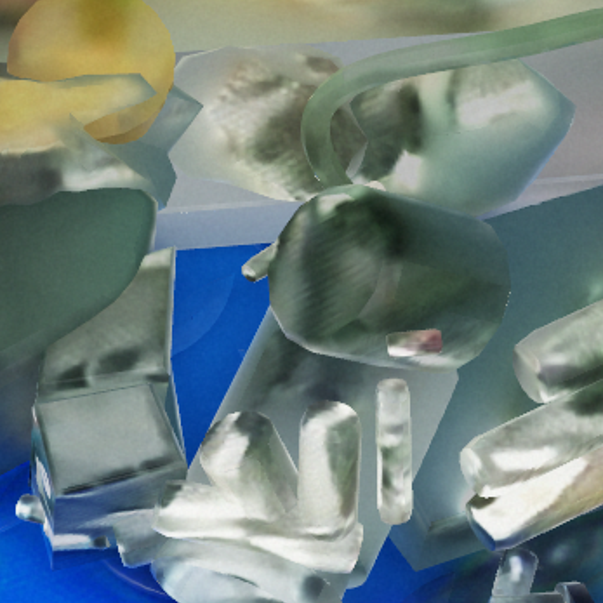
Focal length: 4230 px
Q1. So how far away from us is the yellow cap near (x=72, y=40) in this picture? Reply in plain English.
A1. Along the camera's viewing axis, the yellow cap near (x=72, y=40) is 101.7 cm out.

Q2. So how far away from us is the spot at (x=510, y=423) in this picture? Reply in plain English.
A2. Along the camera's viewing axis, the spot at (x=510, y=423) is 101.1 cm out.

Q3. So how far away from us is the spot at (x=143, y=238) in this picture? Reply in plain English.
A3. Along the camera's viewing axis, the spot at (x=143, y=238) is 100.1 cm out.

Q4. So how far away from us is the spot at (x=442, y=353) in this picture? Reply in plain English.
A4. Along the camera's viewing axis, the spot at (x=442, y=353) is 100.5 cm out.

Q5. So how far away from us is the spot at (x=47, y=364) in this picture? Reply in plain English.
A5. Along the camera's viewing axis, the spot at (x=47, y=364) is 98.9 cm out.

Q6. So how far away from us is the spot at (x=242, y=591) in this picture? Reply in plain English.
A6. Along the camera's viewing axis, the spot at (x=242, y=591) is 103.7 cm out.

Q7. The spot at (x=157, y=87) — depth? Reply in plain English.
A7. The distance between the camera and the spot at (x=157, y=87) comes out to 101.4 cm.

